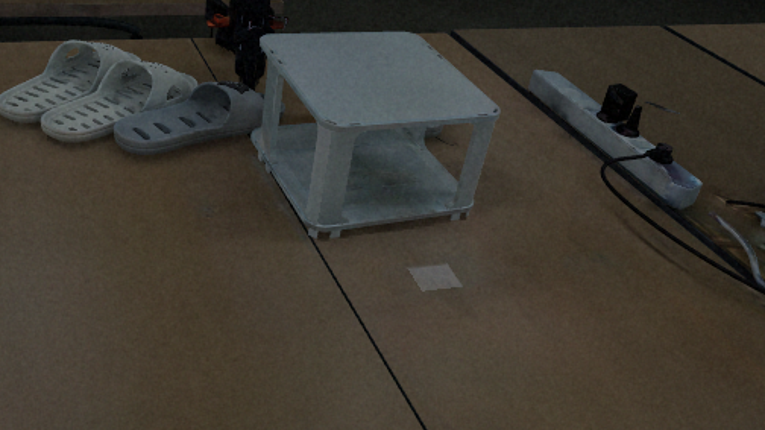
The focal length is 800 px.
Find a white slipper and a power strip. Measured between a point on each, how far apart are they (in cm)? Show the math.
White slipper: at (90, 108), depth ≈ 117.2 cm
Power strip: at (676, 195), depth ≈ 116.6 cm
Difference across the image ≈ 86.5 cm
Depth difference = 117.2 − 116.6 = 0.6 cm
Straight-line distance = √(difference across the image² + depth difference²) = √(86.5² + 0.6²) = 86.5 cm
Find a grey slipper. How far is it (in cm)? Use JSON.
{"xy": [204, 113], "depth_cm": 119.8}
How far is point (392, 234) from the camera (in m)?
1.030
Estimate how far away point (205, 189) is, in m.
1.056
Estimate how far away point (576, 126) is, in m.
1.347
